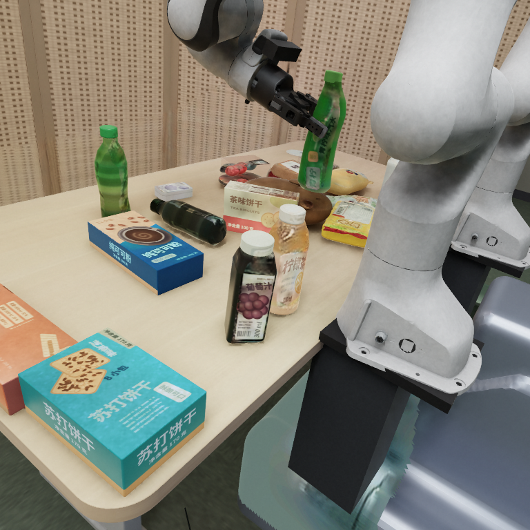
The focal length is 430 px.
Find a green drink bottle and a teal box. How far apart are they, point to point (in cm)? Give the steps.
Green drink bottle: pixel (113, 198), depth ≈ 83.2 cm
Teal box: pixel (96, 393), depth ≈ 43.4 cm
Difference across the image ≈ 29.6 cm
Depth difference = 83.2 − 43.4 = 39.8 cm
Straight-line distance = √(difference across the image² + depth difference²) = √(29.6² + 39.8²) = 49.6 cm
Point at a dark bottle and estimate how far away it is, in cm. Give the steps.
Pixel: (196, 219)
Edge pixels: (186, 233), (197, 207)
Size in pixels = √((197 − 186)² + (233 − 207)²) = 28 px
True size ≈ 5.5 cm
Depth = focal length × true size ÷ size in pixels = 430 × 5.5 ÷ 28 = 84.5 cm
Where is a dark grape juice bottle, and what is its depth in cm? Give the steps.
Pixel: (252, 326)
Edge pixels: (227, 294), (271, 300)
Size in pixels = √((271 − 227)² + (300 − 294)²) = 44 px
True size ≈ 6.4 cm
Depth = focal length × true size ÷ size in pixels = 430 × 6.4 ÷ 44 = 62.5 cm
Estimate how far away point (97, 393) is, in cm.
43.5
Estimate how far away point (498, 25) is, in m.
0.430
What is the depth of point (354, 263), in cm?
87.4
